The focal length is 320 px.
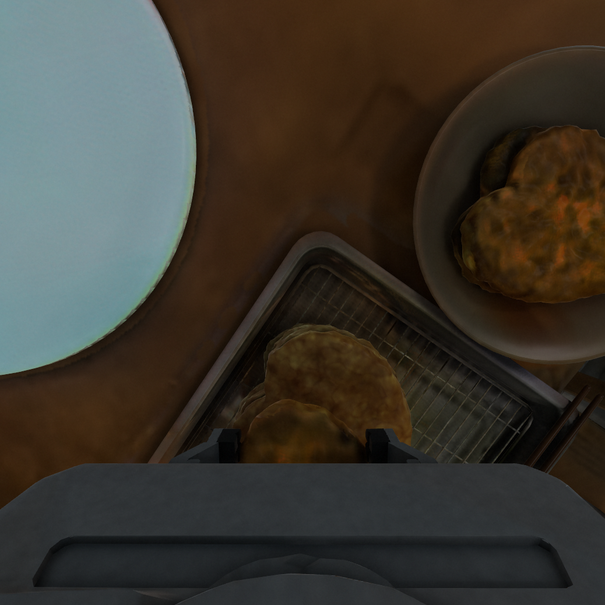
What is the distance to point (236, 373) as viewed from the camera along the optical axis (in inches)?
11.05

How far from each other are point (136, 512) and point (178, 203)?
223mm

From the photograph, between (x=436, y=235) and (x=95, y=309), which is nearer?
(x=436, y=235)

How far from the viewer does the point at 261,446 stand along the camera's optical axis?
17.0 cm

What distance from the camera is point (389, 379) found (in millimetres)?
221

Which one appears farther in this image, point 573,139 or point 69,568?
point 573,139

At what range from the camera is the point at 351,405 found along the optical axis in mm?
221

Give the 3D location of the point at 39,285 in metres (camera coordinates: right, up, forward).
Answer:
(-0.210, 0.013, 0.258)

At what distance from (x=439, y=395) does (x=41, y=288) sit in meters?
0.356

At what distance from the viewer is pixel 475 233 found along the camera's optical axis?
22.4 cm

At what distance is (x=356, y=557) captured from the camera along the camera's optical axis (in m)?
0.089

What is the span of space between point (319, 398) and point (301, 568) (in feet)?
0.492

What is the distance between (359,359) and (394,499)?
0.113m

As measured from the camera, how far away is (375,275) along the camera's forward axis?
0.255 m

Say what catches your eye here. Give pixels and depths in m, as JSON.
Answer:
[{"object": "heart cake", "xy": [549, 197], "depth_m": 0.223}, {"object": "brown wooden chopsticks", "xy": [591, 407], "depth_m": 0.265}, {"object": "wooden chopstick", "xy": [531, 463], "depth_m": 0.265}]

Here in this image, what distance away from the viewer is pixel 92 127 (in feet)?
0.807

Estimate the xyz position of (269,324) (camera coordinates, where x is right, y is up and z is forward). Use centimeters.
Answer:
(-2.9, -1.9, 27.8)

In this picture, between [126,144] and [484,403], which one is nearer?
[126,144]
